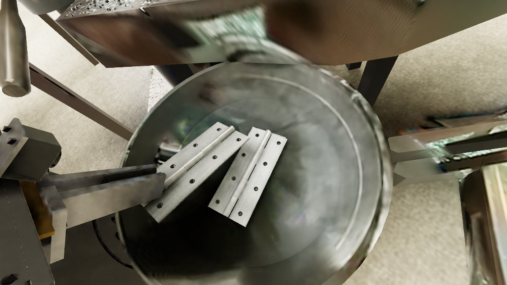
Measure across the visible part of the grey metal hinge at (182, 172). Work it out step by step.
True size ≈ 12.8 cm
Edges: (144, 208), (232, 126)
Apparent size = sqrt((232 - 144)^2 + (208 - 126)^2) = 120 px
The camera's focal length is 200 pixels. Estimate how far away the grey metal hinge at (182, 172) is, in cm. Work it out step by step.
Distance from the camera = focal length * true size / apparent size = 200 * 12.8 / 120 = 21.3 cm
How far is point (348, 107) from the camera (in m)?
0.252
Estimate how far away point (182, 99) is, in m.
0.318
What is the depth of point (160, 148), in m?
0.303
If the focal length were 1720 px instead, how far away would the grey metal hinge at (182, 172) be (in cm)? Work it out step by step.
Distance from the camera = focal length * true size / apparent size = 1720 * 12.8 / 120 = 183.5 cm
